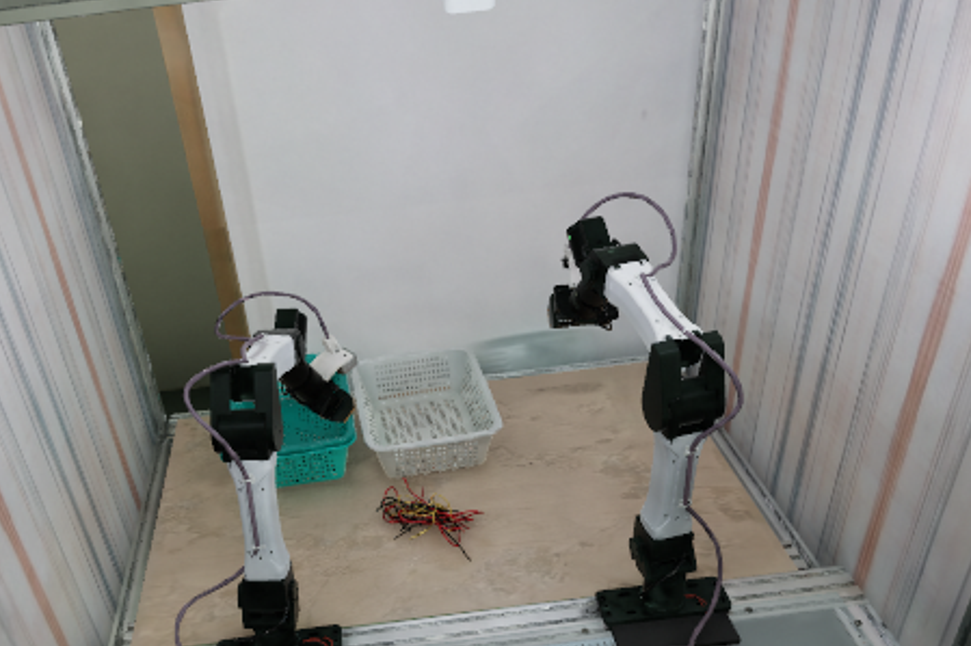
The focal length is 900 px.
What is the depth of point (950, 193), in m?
1.11
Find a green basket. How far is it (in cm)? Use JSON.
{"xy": [340, 461], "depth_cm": 175.1}
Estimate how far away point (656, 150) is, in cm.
186.6
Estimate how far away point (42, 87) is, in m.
1.61
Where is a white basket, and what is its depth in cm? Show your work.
Position in the image: (364, 379)
Edges: (361, 422), (495, 400)
Apparent span = sqrt((495 - 361)^2 + (422 - 400)^2) = 136 px
Actual span ≈ 26.9 cm
Distance from the camera = focal length * actual span / apparent span = 900 * 26.9 / 136 = 178.0 cm
